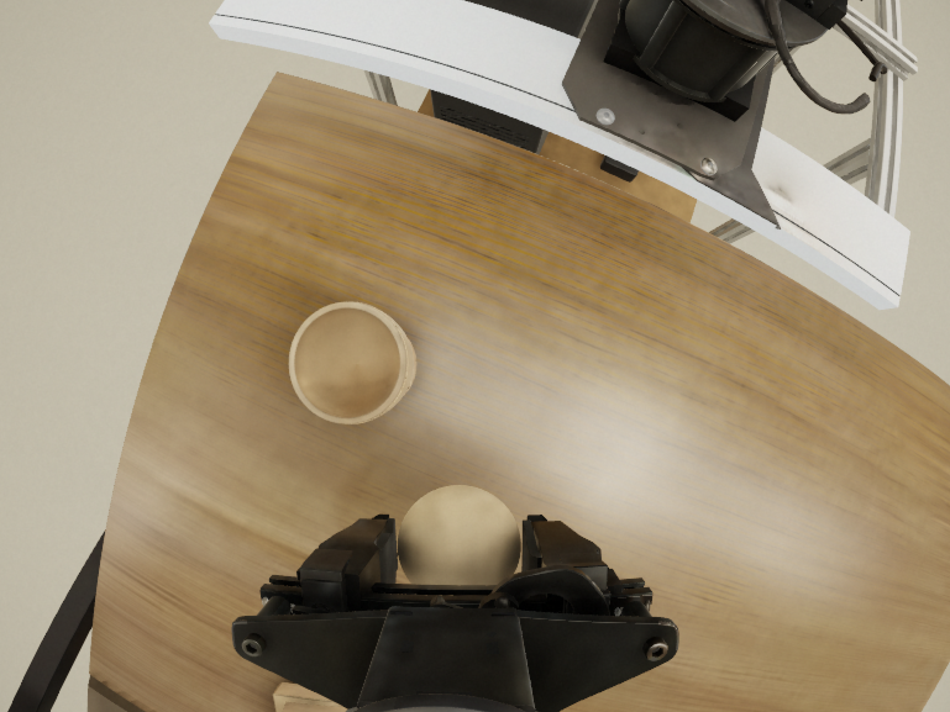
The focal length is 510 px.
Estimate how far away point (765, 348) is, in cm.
24.6
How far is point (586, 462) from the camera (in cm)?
24.6
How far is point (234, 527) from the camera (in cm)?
24.5
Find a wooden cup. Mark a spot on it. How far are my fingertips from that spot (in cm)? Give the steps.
Where the fingertips would meet: pixel (459, 546), depth: about 16.6 cm
Wooden cup: pixel (344, 379), depth: about 20.7 cm
Ahead = object depth - fingertip depth = 20.7 - 16.6 = 4.1 cm
Right of the fingertips: about -4.8 cm
Down from the fingertips: about -5.5 cm
Total distance = sqrt(ahead^2 + right^2 + down^2) = sqrt(4.1^2 + (-4.8)^2 + (-5.5)^2) = 8.4 cm
